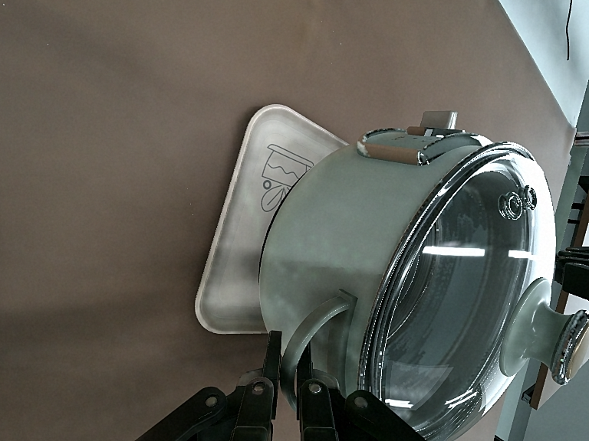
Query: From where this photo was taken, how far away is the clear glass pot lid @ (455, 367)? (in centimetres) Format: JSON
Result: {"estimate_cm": 15.7}
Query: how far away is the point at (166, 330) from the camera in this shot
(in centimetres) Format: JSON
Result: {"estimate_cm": 24.5}
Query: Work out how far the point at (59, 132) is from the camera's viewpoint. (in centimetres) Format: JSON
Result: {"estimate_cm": 18.3}
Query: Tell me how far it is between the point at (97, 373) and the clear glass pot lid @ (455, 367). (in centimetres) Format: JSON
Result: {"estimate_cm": 25.5}
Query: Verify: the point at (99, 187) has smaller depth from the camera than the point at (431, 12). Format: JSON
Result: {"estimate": true}
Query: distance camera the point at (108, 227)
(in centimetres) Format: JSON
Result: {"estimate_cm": 20.7}
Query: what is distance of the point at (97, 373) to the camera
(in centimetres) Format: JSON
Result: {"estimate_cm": 22.0}
